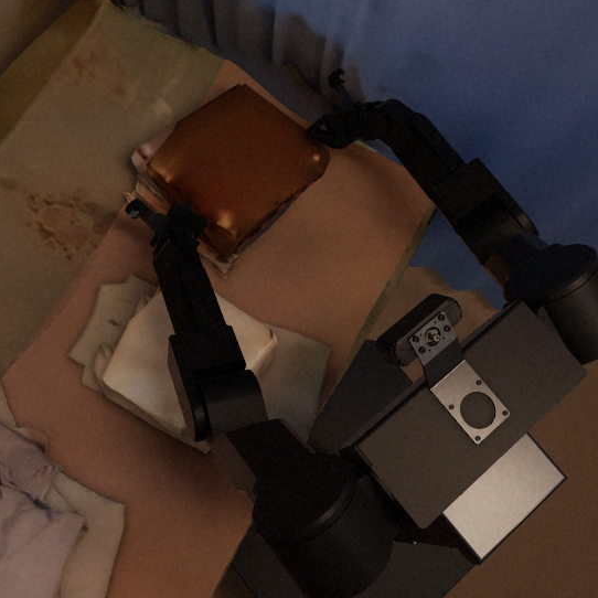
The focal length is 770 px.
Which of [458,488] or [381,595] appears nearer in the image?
[458,488]

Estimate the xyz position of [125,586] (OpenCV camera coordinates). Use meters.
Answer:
(-0.311, 0.514, 1.390)

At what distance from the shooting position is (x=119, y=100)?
5.356 feet

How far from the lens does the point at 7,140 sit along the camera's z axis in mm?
1576

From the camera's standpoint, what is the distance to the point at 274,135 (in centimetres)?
153.1

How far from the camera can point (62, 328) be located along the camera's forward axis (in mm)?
1493

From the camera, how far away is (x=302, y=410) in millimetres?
1497

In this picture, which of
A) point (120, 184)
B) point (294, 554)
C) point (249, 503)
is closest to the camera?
point (294, 554)

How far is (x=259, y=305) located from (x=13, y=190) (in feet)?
1.80

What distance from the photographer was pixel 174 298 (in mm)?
1253

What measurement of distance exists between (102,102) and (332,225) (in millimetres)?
556

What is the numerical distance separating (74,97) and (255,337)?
65.3 centimetres

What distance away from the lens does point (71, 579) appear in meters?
1.36

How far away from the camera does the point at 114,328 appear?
4.911 feet

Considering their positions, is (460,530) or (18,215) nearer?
(460,530)

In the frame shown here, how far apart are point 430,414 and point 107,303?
0.86m

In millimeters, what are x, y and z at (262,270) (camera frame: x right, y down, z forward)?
(-76, -58, 1577)
